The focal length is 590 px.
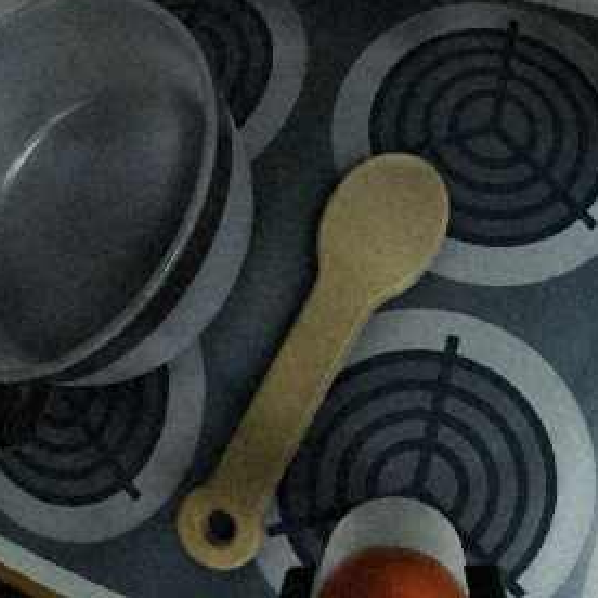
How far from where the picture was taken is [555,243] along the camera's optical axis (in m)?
0.184

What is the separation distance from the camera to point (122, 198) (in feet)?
0.700

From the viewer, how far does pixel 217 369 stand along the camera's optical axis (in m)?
0.197

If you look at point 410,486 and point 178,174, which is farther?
point 178,174

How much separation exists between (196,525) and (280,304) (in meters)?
0.078

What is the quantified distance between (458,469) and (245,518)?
6.9 cm

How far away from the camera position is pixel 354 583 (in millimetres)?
89

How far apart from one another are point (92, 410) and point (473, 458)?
0.133m

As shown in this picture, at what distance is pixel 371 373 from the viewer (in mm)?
188

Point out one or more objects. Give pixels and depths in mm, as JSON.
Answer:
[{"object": "gray pot", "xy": [94, 100], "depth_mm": 222}, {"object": "white shaker", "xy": [397, 568], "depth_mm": 89}, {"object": "wooden spoon", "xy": [393, 224], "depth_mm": 185}]

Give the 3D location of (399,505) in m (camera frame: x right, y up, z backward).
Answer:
(0.022, -0.048, -0.129)

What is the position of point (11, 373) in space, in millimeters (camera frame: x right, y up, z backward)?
(-77, -20, -144)

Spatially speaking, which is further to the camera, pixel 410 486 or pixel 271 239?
pixel 271 239

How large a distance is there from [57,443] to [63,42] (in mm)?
144

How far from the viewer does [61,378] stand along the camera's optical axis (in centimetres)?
15.0

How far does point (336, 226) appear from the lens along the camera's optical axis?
188mm

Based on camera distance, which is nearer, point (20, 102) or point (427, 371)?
point (427, 371)

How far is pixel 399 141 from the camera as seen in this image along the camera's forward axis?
0.201 m
